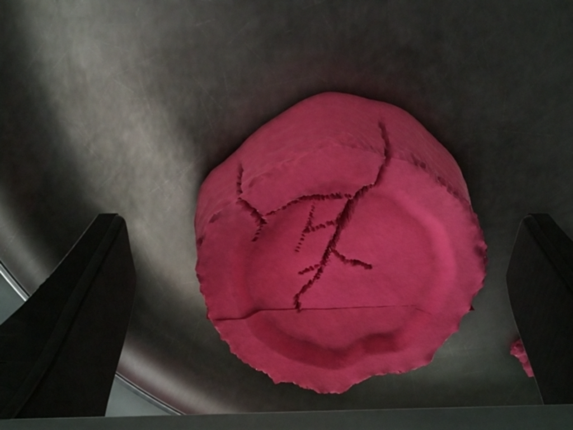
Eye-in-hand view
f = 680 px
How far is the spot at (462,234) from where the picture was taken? 0.151m
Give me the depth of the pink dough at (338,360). 0.166m
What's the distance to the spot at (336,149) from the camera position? 0.138m
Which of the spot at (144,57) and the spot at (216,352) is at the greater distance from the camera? the spot at (216,352)
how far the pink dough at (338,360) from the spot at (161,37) 0.088m
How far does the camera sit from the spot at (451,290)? 0.159m
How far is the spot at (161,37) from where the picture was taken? 0.156m
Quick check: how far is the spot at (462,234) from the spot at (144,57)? 0.084m
